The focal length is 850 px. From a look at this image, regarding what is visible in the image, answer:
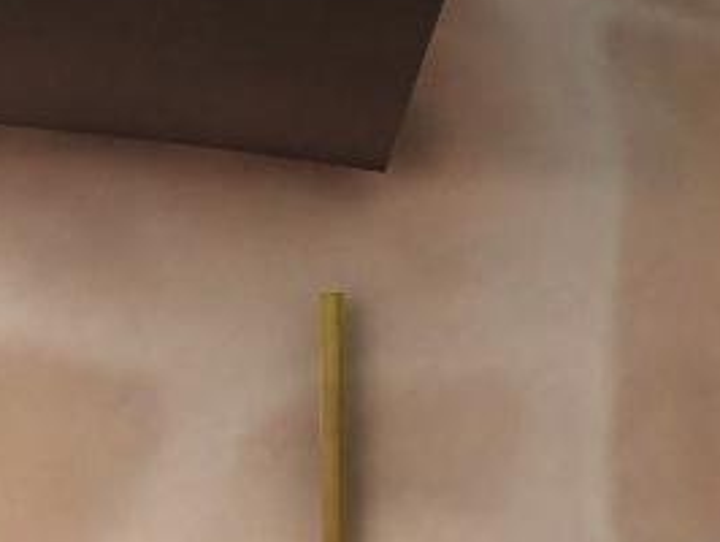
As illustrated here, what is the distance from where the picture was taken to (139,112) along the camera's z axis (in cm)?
11.0

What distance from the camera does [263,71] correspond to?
91mm

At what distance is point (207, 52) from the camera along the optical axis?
3.44 inches

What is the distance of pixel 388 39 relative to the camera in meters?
0.08

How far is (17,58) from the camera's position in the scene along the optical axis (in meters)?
0.09

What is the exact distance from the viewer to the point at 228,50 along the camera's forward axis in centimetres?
8.6
